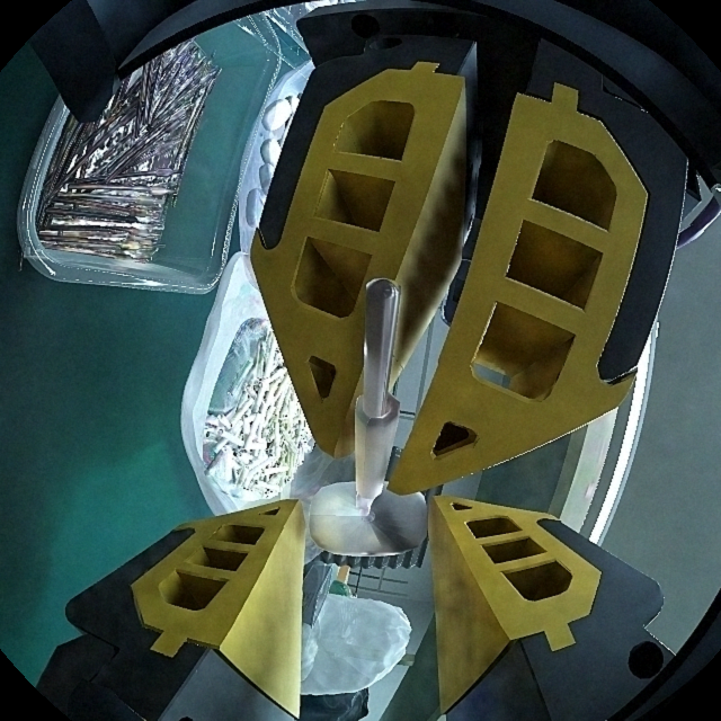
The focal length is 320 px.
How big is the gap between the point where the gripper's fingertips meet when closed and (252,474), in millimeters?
201

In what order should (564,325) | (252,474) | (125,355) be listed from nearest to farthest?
1. (564,325)
2. (125,355)
3. (252,474)

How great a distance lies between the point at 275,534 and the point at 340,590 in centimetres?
142.6

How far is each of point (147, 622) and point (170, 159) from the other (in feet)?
0.651

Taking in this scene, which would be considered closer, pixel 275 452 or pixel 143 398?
pixel 143 398

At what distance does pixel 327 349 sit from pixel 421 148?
0.102 feet

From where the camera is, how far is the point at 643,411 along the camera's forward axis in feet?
2.635

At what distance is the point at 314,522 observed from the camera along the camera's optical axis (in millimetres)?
80

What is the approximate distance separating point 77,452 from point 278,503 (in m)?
0.123

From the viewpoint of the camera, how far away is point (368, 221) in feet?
0.169

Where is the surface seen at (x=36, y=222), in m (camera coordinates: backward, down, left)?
(-0.064, -0.050, 0.117)

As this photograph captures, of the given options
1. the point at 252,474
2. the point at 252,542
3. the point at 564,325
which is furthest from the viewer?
the point at 252,474

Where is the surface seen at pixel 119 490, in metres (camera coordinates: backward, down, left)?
(-0.139, 0.077, 0.142)

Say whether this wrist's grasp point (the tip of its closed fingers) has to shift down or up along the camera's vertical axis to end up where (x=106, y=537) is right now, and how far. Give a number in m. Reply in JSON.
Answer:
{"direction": "down", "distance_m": 0.060}

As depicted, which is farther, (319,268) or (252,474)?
(252,474)

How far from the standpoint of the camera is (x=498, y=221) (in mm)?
33

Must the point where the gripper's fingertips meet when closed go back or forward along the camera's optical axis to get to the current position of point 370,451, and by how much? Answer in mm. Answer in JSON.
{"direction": "back", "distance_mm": 47}

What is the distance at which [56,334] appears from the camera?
0.313 feet

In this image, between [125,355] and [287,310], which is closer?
[287,310]

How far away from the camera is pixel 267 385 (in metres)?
0.266

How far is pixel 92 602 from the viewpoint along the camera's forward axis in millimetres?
25

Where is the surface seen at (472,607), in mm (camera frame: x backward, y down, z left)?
(-39, 41, -19)

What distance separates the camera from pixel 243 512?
72 mm

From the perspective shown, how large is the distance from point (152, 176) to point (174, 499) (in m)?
0.213

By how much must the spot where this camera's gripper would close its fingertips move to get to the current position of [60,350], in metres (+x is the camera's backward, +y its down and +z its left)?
(-0.011, -0.049, 0.138)

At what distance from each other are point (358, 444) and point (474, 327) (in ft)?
0.070

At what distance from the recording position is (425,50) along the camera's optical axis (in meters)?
0.033
